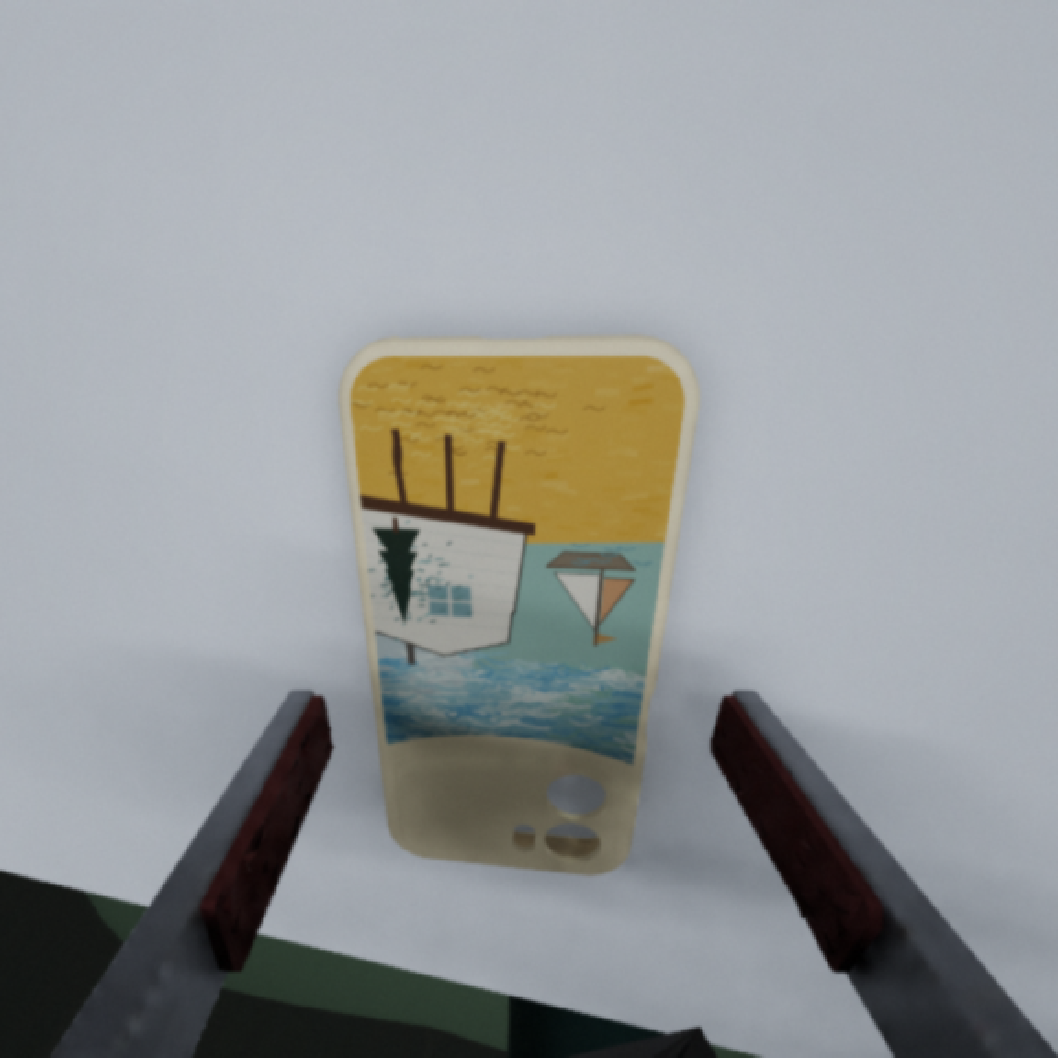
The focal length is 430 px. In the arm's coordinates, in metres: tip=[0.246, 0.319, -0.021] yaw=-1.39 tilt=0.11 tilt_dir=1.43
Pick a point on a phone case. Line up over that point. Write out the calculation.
Phone case: at (452, 491)
Where the gripper would land: (524, 667)
Offset right in the image ≈ -0.018 m
Offset up in the image ≈ 0.049 m
Image right, in the arm's axes = (cos(yaw), sin(yaw)) = (cos(-1.39), sin(-1.39)) = (0.180, -0.984)
Image up, in the arm's axes = (-sin(yaw), cos(yaw)) = (0.984, 0.180)
Move = offset right × image right + offset up × image up = -0.018 × (0.180, -0.984) + 0.049 × (0.984, 0.180) = (0.045, 0.027) m
Goal = tip + move = (0.246, 0.319) + (0.045, 0.027) = (0.291, 0.346) m
Length of the move = √(0.045² + 0.027²) = 0.052 m
Lined up already (within 0.02 m)? 0.052 ≥ 0.02, so no
